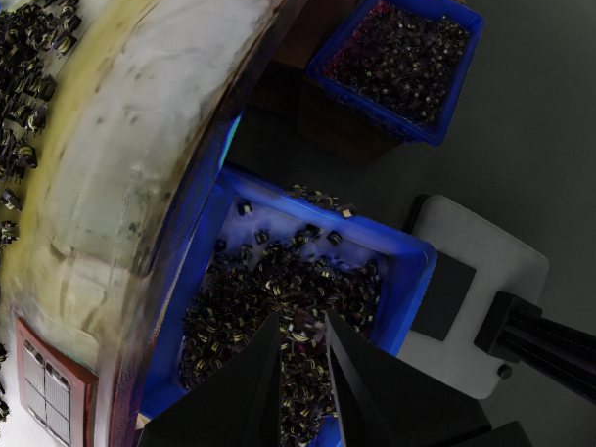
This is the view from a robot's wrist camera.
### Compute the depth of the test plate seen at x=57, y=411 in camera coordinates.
Looks like 0.11 meters.

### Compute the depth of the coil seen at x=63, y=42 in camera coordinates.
Looks like 0.12 meters.

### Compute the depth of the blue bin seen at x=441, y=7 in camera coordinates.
Looks like 0.42 meters.

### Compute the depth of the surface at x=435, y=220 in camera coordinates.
Looks like 0.62 meters.

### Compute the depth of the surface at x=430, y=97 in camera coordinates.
Looks like 0.40 meters.

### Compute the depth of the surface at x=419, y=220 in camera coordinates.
Looks like 0.66 meters.

